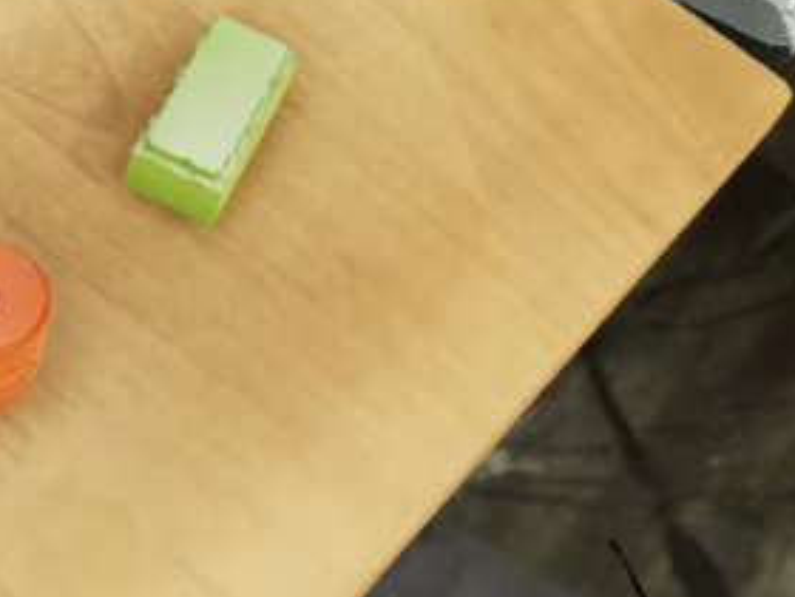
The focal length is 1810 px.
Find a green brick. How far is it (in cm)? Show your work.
Location: (220, 143)
Edges: (164, 201), (257, 31)
Apparent size = sqrt((257 - 164)**2 + (201 - 31)**2) = 194 px
Real size ~ 6.5 cm
Depth = focal length * real size / apparent size = 1810 * 6.5 / 194 = 60.6 cm
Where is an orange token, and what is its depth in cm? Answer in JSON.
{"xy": [9, 328], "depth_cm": 50.0}
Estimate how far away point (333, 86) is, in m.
0.622
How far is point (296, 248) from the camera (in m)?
0.582
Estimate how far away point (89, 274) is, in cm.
56.1
